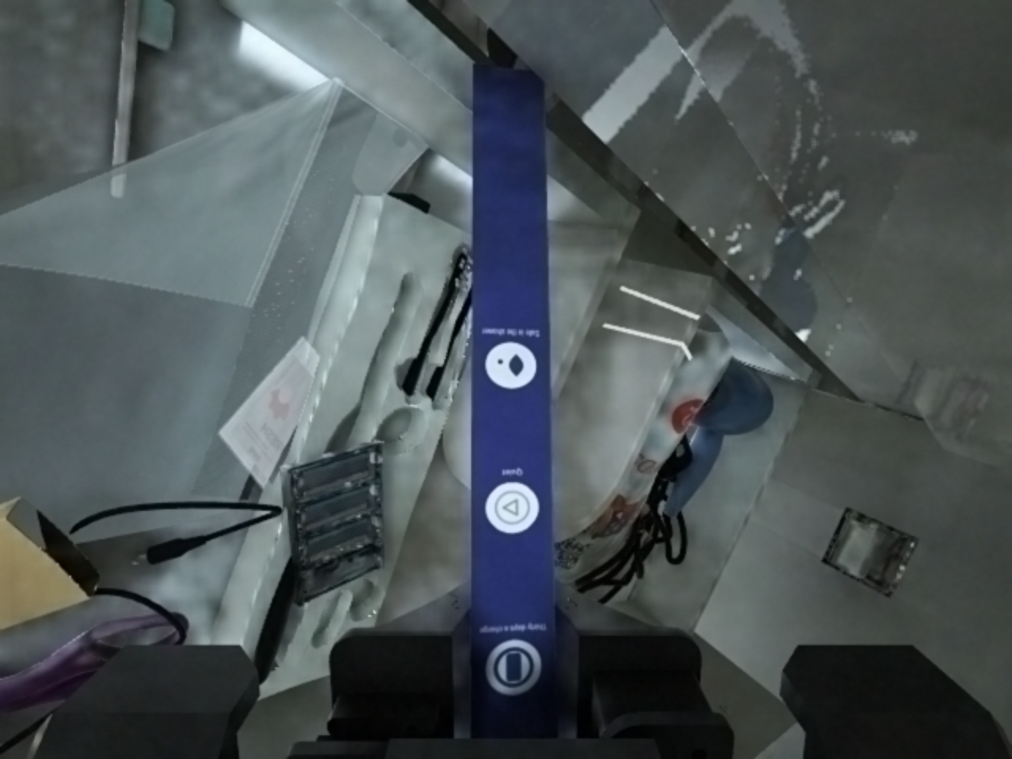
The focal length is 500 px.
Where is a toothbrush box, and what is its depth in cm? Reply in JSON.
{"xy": [505, 105], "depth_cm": 16.3}
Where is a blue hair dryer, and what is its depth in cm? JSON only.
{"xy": [740, 399], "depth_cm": 45.7}
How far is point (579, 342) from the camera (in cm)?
28.2
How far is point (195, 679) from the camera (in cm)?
10.1
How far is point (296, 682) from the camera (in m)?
0.28
